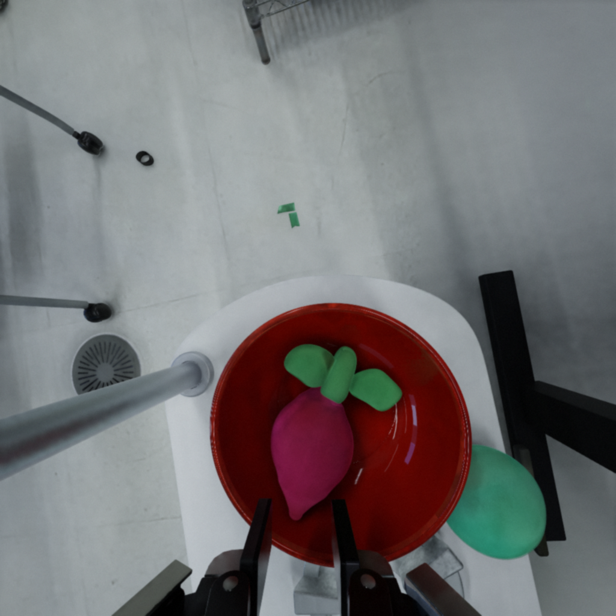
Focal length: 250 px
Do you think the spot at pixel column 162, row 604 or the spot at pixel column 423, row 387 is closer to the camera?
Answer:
The spot at pixel column 162, row 604
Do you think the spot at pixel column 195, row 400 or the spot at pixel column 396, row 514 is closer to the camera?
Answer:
The spot at pixel column 396, row 514
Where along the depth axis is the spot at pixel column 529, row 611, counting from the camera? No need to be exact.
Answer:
8 inches
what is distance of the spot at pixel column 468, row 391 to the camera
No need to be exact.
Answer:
9 inches
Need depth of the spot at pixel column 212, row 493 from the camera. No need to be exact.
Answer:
10 inches
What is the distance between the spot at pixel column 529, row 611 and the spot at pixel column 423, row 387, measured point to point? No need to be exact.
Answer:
9 inches
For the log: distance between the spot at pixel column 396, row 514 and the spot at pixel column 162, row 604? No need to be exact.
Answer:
6 inches
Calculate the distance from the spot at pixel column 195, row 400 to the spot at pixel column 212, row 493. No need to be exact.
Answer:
4 inches
